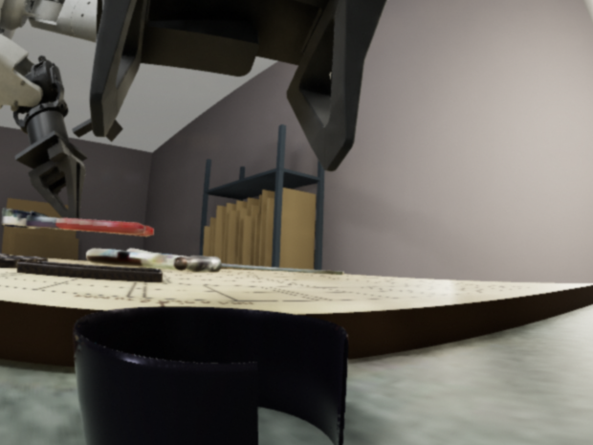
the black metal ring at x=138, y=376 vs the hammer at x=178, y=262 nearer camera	black metal ring
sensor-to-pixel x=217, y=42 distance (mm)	137
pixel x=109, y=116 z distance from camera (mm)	83
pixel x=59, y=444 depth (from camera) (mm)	44
